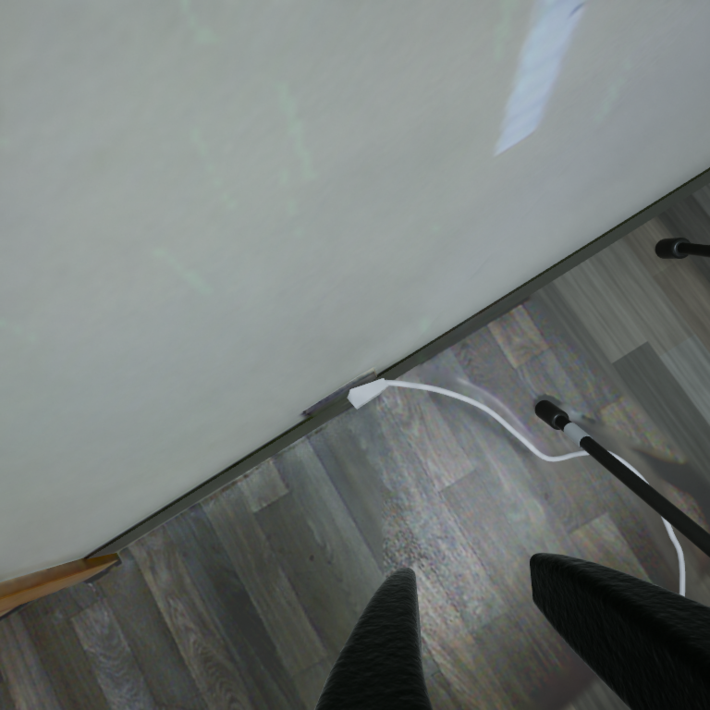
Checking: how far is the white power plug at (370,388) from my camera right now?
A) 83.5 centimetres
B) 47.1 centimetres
A
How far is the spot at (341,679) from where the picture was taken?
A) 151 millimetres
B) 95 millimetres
B
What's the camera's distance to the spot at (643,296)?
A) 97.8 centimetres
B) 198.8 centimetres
A
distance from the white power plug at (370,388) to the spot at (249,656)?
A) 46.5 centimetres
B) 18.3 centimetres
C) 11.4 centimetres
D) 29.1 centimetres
A
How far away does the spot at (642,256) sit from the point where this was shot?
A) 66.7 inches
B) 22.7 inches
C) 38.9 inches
C
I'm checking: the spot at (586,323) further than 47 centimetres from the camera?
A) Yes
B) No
A
